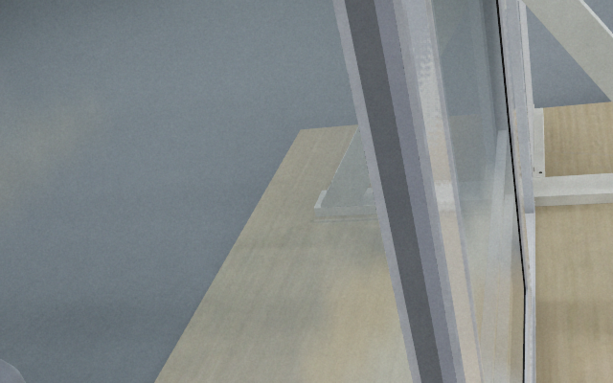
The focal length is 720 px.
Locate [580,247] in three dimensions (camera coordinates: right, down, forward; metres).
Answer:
(0.532, 0.109, 1.400)

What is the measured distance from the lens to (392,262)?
0.39 metres

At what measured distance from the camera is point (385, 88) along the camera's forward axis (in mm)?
336

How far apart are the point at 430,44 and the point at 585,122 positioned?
158.0cm

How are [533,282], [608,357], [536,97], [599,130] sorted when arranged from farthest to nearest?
[536,97] → [599,130] → [533,282] → [608,357]

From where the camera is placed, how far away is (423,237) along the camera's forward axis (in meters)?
0.38

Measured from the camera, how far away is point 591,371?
44.64 inches

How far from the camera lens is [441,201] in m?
0.38

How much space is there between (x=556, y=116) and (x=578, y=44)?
55.7 centimetres

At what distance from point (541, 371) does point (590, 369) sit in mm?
74

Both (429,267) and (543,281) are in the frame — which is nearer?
(429,267)

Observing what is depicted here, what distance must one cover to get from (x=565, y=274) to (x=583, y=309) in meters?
0.10

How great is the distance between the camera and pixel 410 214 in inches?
14.57

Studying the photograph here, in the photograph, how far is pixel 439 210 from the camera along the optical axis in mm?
369

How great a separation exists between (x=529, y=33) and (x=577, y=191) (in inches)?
43.46

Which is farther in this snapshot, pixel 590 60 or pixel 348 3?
pixel 590 60

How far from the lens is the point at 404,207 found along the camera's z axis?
369 mm

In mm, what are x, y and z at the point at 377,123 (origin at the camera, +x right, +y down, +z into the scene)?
(34, -32, 347)

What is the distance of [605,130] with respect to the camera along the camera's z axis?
1757 mm

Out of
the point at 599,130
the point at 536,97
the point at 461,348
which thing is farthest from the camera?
the point at 536,97

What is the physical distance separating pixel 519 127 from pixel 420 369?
3.589ft

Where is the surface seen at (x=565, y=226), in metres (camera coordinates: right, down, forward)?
(0.527, 0.071, 1.468)

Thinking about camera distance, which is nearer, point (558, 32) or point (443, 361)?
point (443, 361)
